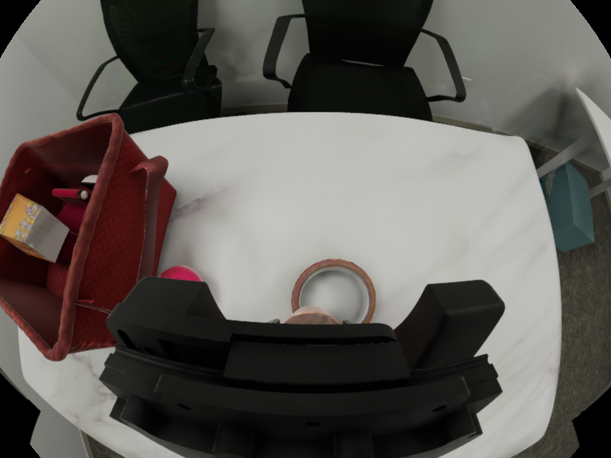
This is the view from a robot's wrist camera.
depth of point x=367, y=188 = 330 mm.
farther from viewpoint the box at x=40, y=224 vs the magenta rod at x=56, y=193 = The magenta rod.
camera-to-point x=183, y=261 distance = 306 mm.
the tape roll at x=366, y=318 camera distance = 246 mm.
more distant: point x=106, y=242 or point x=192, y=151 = Point x=192, y=151.
